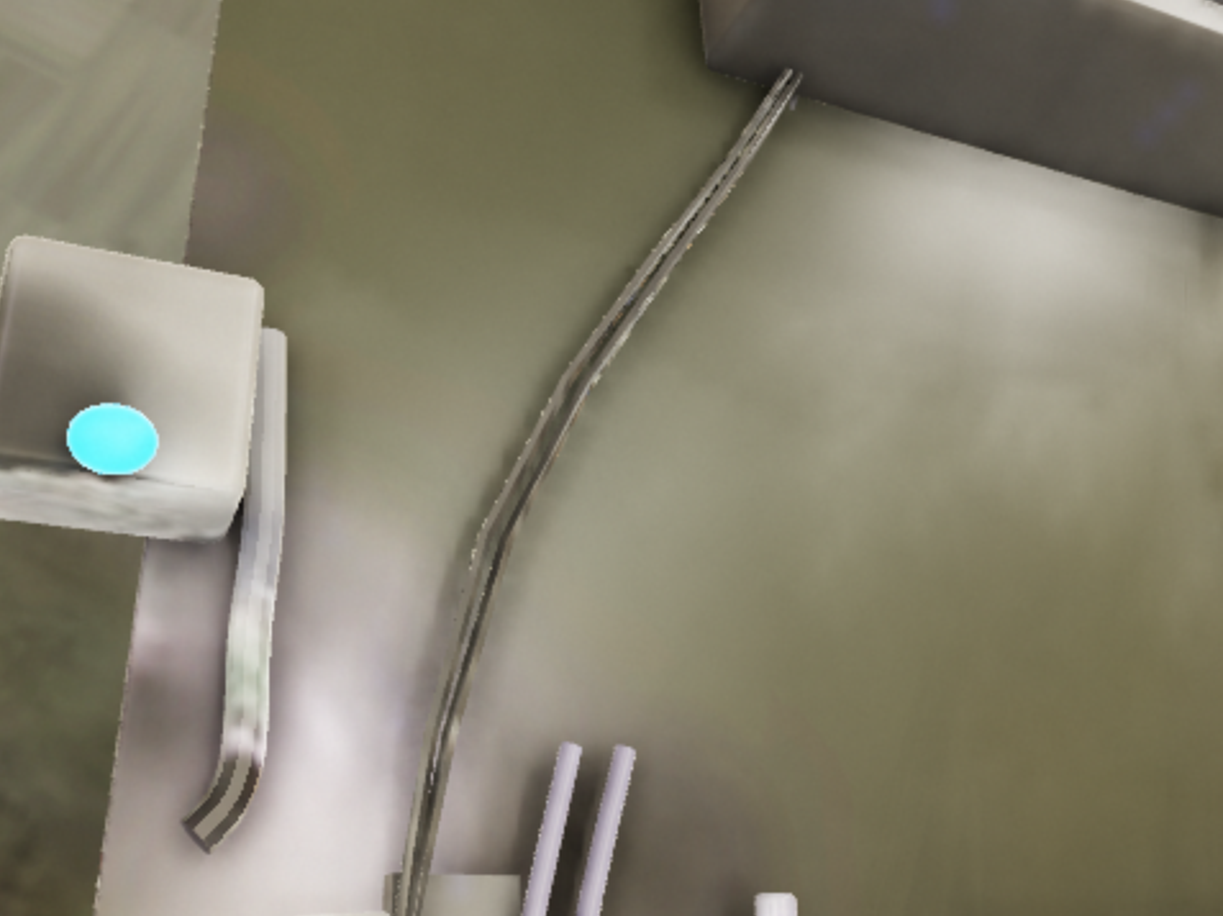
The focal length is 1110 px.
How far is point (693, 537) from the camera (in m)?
0.40
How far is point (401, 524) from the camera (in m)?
0.36
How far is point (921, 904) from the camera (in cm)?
37.0
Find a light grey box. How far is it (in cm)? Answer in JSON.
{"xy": [126, 411], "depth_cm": 27.8}
